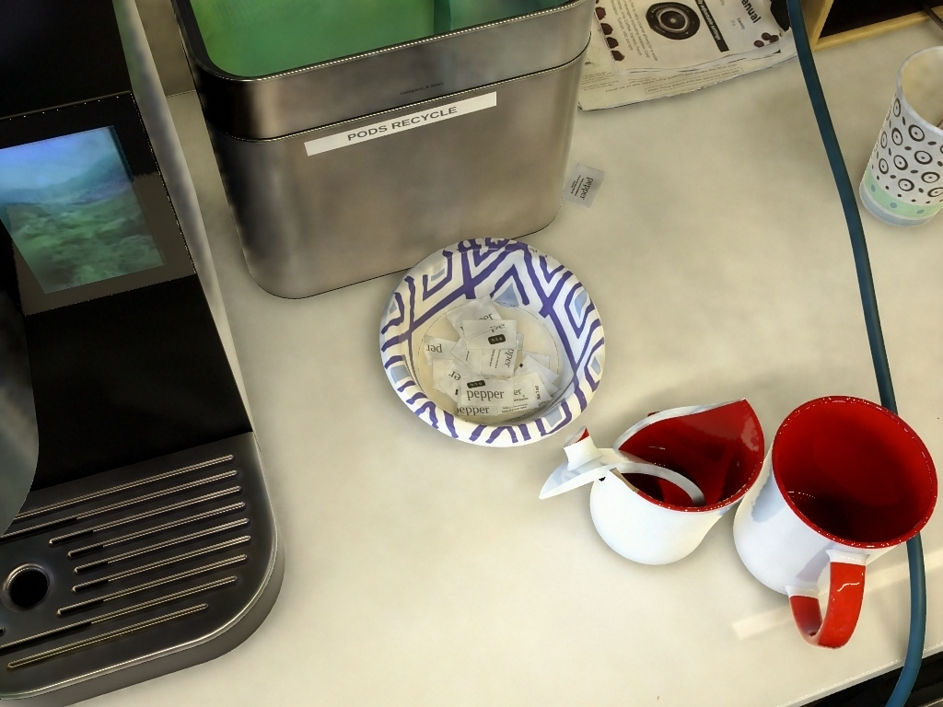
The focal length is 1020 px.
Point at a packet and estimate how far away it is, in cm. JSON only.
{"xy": [476, 307], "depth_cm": 72.2}
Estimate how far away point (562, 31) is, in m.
0.592
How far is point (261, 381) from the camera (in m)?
0.693
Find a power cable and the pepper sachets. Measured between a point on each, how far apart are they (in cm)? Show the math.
Power cable: at (868, 307), depth ≈ 62.8 cm
Pepper sachets: at (460, 358), depth ≈ 70.0 cm
Offset in the image plane ≈ 25.4 cm
Depth offset = 70.0 - 62.8 = 7.2 cm
Straight-line distance = √(offset in the image plane² + depth offset²) = √(25.4² + 7.2²) = 26.4 cm
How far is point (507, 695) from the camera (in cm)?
59.4
